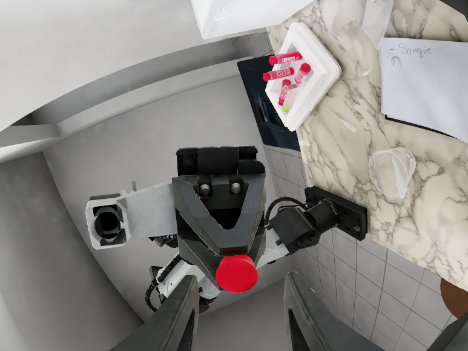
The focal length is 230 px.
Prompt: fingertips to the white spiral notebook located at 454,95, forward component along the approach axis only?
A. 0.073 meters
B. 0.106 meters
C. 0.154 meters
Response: B. 0.106 meters

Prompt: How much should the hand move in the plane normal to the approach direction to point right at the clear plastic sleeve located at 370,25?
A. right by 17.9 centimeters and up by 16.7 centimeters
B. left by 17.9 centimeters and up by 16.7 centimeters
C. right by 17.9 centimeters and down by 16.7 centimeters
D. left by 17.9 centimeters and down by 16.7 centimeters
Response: A. right by 17.9 centimeters and up by 16.7 centimeters

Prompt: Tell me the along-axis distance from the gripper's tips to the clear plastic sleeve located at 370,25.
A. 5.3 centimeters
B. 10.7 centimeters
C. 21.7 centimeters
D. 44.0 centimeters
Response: C. 21.7 centimeters

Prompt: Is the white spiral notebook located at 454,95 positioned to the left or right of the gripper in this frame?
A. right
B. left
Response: A. right

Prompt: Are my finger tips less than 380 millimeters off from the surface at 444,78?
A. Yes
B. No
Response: A. Yes

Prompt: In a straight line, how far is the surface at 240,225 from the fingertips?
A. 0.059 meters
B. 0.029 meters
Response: B. 0.029 meters

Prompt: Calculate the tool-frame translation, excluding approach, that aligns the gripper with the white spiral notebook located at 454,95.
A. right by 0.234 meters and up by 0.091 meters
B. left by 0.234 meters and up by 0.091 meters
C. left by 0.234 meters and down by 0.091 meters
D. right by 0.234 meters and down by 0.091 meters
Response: A. right by 0.234 meters and up by 0.091 meters

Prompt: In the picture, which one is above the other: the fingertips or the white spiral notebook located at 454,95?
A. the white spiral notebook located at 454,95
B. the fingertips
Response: A. the white spiral notebook located at 454,95

